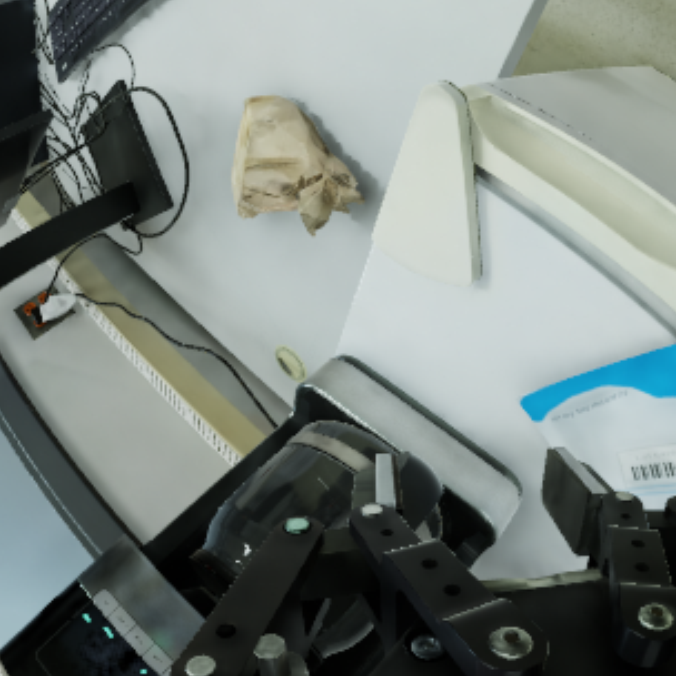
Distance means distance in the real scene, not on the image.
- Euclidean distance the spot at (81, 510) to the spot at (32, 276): 56.7 cm.
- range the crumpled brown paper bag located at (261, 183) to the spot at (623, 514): 44.0 cm.
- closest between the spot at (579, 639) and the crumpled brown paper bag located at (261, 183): The spot at (579, 639).
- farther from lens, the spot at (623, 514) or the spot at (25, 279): The spot at (25, 279).
